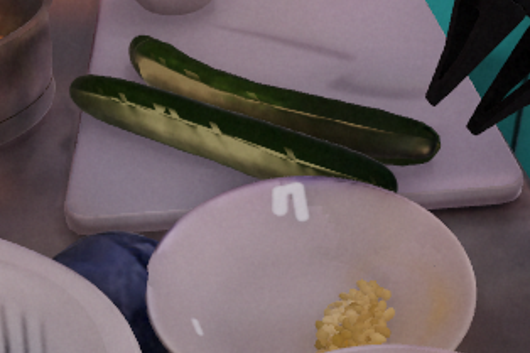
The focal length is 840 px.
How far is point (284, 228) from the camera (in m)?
0.533
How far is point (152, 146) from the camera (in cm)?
62.9
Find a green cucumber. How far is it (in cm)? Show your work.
Position in the image: (184, 134)
Edge pixels: (225, 165), (242, 113)
Apparent size = √((242 − 225)² + (165 − 113)²) = 55 px
Physical size ≈ 3.9 cm
Distance = focal length × physical size ÷ apparent size = 840 × 3.9 ÷ 55 = 59.6 cm
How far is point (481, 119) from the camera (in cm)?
50.9
